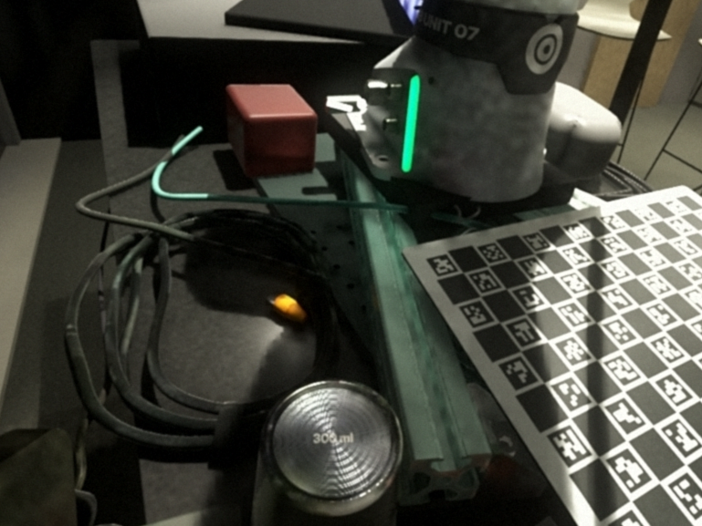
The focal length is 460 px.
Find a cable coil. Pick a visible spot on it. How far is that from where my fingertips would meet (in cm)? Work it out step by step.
Where the fingertips would meet: at (393, 441), depth ≈ 7.5 cm
Cable coil: at (319, 294), depth ≈ 32.5 cm
Ahead = object depth − fingertip depth = 32.5 − 7.5 = 25.0 cm
Right of the fingertips ≈ -5.4 cm
Down from the fingertips ≈ 1.5 cm
Straight-line distance = √(ahead² + right² + down²) = √(25.0² + (-5.4)² + 1.5²) = 25.6 cm
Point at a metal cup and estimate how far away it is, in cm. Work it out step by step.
Pixel: (327, 465)
Edge pixels: (254, 491), (397, 499)
Size in the image = √((397 − 254)² + (499 − 491)²) = 143 px
True size ≈ 5.8 cm
Distance = focal length × true size / size in the image = 460 × 5.8 / 143 = 18.7 cm
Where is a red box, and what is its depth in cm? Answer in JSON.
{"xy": [273, 120], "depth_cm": 44.3}
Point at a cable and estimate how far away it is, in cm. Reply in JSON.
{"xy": [299, 201], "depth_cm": 37.0}
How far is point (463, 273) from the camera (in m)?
0.290
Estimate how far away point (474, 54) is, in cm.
32.3
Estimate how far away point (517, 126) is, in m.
0.352
